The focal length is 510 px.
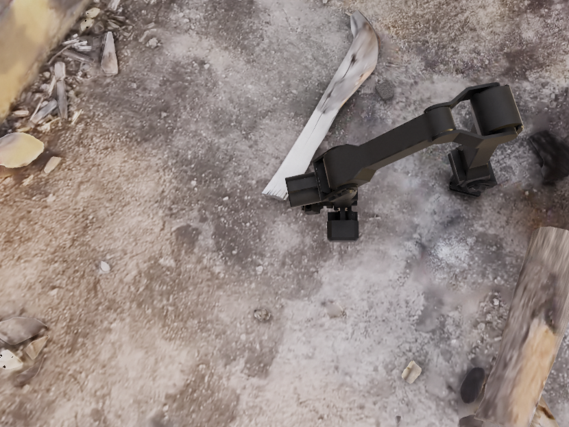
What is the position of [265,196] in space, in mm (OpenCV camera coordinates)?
(-43, -39, 1146)

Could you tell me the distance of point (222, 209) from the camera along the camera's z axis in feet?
3.771

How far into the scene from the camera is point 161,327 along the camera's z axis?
3.623 feet

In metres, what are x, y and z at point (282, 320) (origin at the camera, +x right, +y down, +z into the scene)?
(-0.004, 0.226, 1.080)

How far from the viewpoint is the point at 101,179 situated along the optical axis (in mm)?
1198

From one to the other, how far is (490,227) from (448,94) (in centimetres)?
31.7

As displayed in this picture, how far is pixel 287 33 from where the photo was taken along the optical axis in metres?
1.233

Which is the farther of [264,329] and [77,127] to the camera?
[77,127]

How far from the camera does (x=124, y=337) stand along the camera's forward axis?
3.634ft

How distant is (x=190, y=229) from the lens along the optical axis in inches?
45.14

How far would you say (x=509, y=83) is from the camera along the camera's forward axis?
1.145m

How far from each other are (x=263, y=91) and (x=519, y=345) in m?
0.764

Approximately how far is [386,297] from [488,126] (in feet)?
1.542

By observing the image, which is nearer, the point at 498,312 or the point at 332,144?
the point at 498,312

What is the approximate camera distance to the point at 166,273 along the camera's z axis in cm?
113.0

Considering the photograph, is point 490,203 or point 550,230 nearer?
point 550,230

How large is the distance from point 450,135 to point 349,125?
467 millimetres
